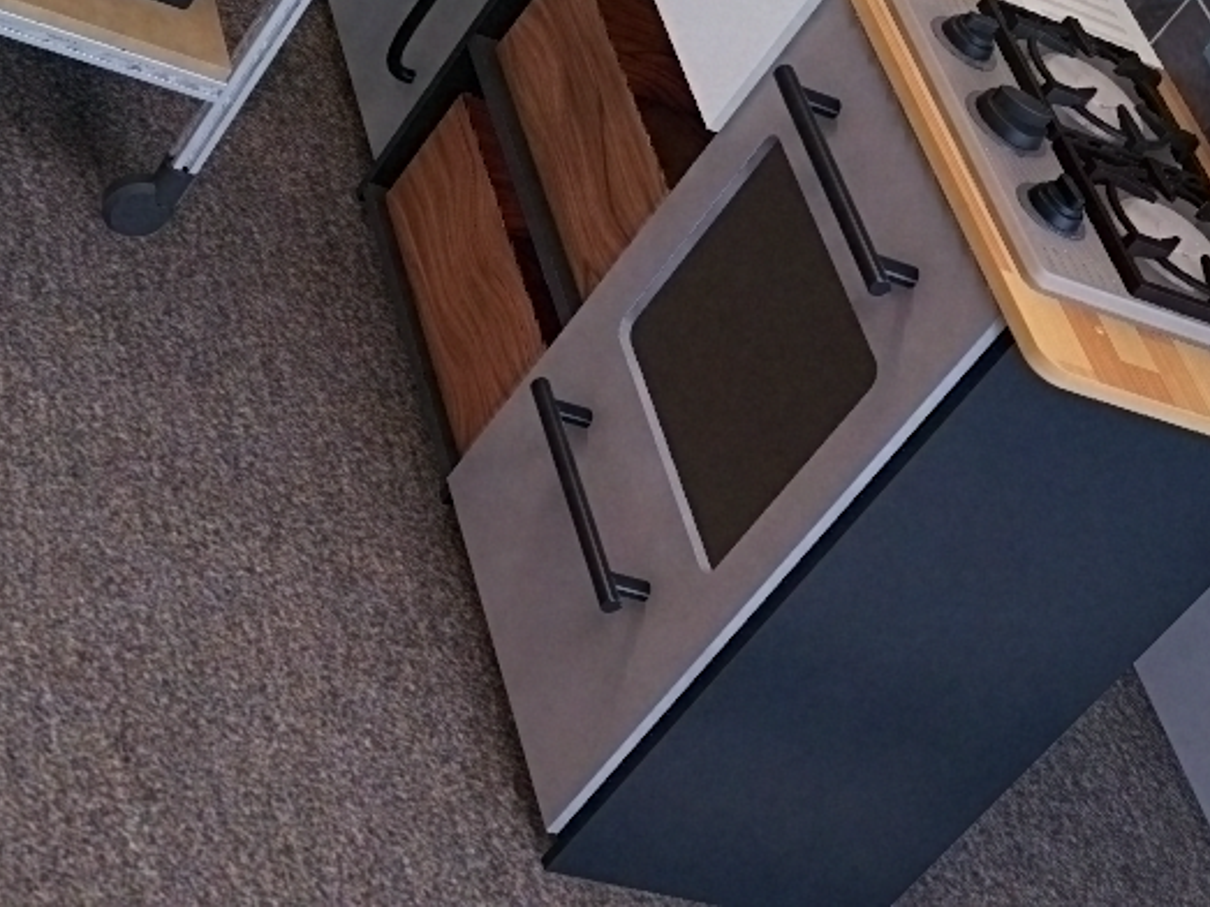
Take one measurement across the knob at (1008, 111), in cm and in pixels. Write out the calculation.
True size ≈ 4.6 cm
Endpoints: (981, 93), (1045, 136)
Apparent size = √((1045 − 981)² + (136 − 93)²) = 77 px
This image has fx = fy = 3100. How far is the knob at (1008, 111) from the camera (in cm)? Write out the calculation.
Distance from the camera = focal length × true size ÷ apparent size = 3100 × 4.6 ÷ 77 = 185.2 cm
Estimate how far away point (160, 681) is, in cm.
197.0
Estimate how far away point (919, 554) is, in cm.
187.6
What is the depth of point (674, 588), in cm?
196.8
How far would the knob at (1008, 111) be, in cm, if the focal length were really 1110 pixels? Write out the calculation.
Distance from the camera = focal length × true size ÷ apparent size = 1110 × 4.6 ÷ 77 = 66.3 cm
